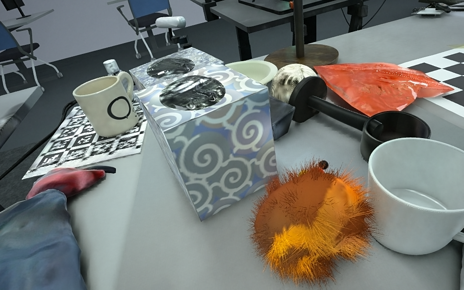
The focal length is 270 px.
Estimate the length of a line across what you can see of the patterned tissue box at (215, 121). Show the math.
Physical span ≈ 16.4 cm
Opposite edges: (191, 71), (251, 193)
Span in pixels = √((251 − 191)² + (193 − 71)²) = 136 px
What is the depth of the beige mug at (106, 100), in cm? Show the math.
Physical span ≈ 12.3 cm
Opposite edges: (99, 77), (118, 135)
Span in pixels = √((118 − 99)² + (135 − 77)²) = 61 px
Distance = focal length × physical span / span in pixels = 270 × 12.3 / 61 = 54.4 cm
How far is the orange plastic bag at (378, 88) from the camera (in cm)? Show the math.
Physical span ≈ 18.0 cm
Opposite edges: (333, 90), (450, 87)
Span in pixels = √((450 − 333)² + (90 − 87)²) = 117 px
Distance = focal length × physical span / span in pixels = 270 × 18.0 / 117 = 41.5 cm
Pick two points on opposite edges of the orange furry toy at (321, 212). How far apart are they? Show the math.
Physical span ≈ 11.1 cm
Opposite edges: (259, 256), (363, 183)
Span in pixels = √((363 − 259)² + (256 − 183)²) = 127 px
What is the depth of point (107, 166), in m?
0.451
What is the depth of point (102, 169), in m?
0.445
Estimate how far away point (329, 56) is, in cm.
60.7
